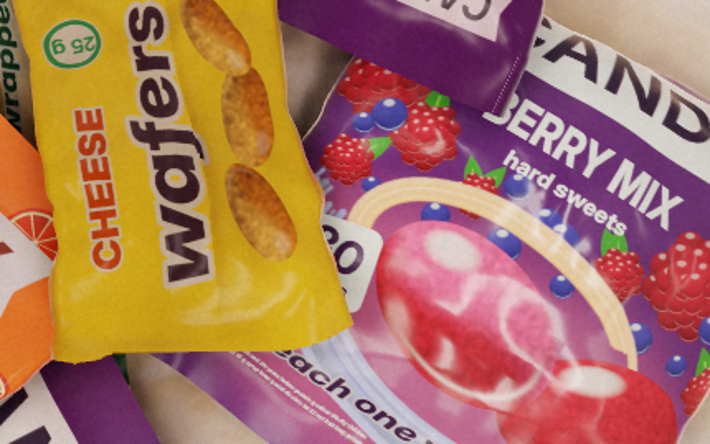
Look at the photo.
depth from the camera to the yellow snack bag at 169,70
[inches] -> ~11.9 inches
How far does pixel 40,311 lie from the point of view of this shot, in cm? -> ~28.5 centimeters
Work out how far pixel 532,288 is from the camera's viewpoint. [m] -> ~0.314 meters
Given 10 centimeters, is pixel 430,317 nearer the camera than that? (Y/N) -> N
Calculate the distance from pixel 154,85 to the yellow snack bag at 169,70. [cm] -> ~0.5 centimeters
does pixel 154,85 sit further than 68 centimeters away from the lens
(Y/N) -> N
